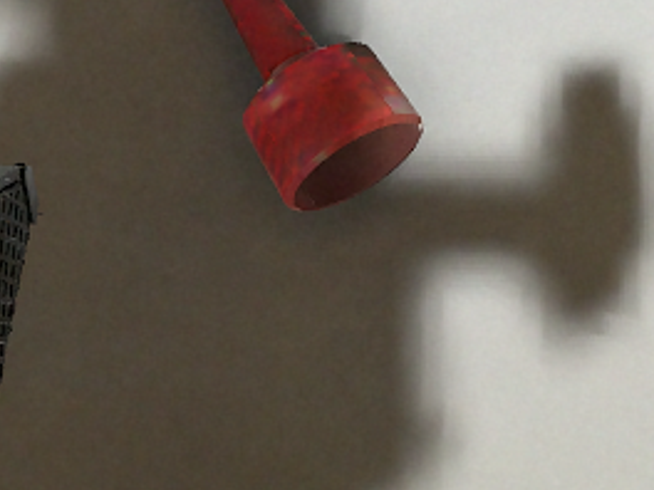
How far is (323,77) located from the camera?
0.19m

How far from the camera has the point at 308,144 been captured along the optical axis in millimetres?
191

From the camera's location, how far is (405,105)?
195mm

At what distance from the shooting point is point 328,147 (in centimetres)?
18.9

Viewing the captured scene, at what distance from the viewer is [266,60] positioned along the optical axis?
203 millimetres

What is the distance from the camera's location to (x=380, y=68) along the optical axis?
19.8 centimetres

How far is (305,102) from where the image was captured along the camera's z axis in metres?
0.19

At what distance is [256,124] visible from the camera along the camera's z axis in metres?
0.20
